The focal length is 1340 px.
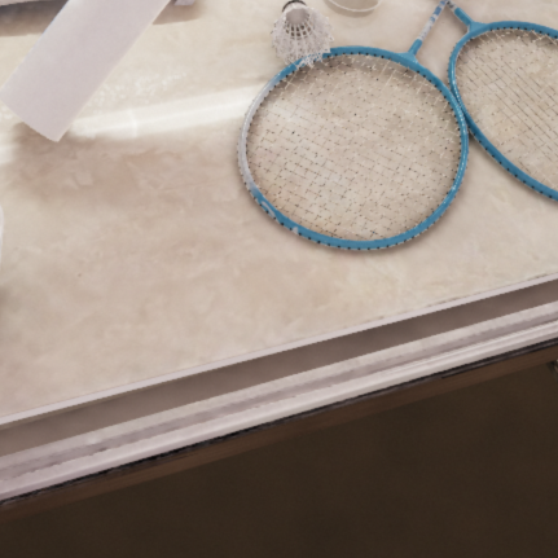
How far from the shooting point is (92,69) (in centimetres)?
109.7

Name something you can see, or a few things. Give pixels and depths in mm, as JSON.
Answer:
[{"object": "white shuttlecock tube", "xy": [73, 40], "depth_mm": 1086}]

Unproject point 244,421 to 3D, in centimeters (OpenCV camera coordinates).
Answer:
(-2.7, 11.2, 104.7)

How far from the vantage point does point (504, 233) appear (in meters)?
1.191

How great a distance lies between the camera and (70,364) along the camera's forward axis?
102.4cm

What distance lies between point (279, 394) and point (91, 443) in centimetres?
15.9

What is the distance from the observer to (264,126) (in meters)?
1.212

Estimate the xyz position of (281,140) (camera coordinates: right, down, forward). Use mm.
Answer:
(2, -125, 1206)

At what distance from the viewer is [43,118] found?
110.0cm

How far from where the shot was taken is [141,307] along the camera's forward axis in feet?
3.504

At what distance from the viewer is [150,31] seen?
1.256m

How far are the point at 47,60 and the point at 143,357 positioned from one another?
0.259m

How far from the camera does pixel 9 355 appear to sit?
1.018 m

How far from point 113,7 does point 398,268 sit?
0.322 metres

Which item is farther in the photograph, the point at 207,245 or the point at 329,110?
the point at 329,110

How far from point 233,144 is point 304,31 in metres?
0.173

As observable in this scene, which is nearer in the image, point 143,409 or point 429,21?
point 143,409

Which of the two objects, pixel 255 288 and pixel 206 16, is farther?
pixel 206 16
